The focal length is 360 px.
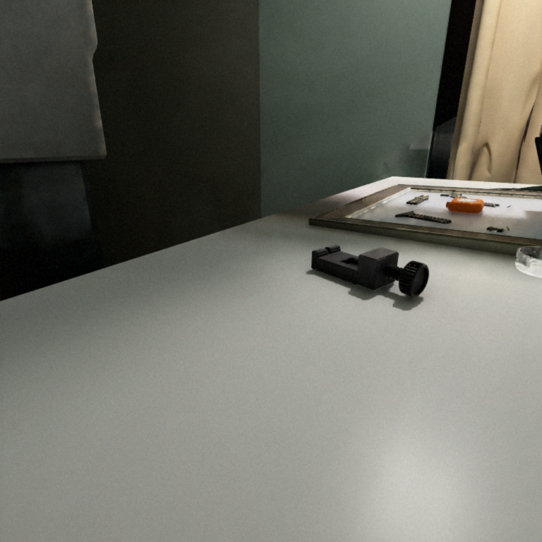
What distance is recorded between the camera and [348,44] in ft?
2.77

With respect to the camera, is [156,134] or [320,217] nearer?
[320,217]

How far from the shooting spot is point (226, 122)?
3.602 ft

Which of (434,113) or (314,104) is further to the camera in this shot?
(314,104)

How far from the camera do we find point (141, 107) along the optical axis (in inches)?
50.37

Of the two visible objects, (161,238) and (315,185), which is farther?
(161,238)

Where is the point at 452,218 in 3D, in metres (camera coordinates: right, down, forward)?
(0.199, -0.057, 0.391)

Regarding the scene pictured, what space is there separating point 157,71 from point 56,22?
905 millimetres

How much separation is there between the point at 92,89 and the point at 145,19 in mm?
957

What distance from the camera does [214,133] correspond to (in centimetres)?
113.6

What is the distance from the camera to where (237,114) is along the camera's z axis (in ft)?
3.51

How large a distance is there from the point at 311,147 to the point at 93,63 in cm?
97.5

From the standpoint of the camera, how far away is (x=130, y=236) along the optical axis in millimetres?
1549

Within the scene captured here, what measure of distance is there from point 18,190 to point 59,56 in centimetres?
15.8

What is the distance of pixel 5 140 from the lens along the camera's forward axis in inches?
15.15

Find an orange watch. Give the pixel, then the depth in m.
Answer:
(475,205), 0.403 m

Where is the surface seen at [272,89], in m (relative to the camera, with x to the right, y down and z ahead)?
(0.003, -0.500, 0.983)

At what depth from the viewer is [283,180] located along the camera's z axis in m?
1.05
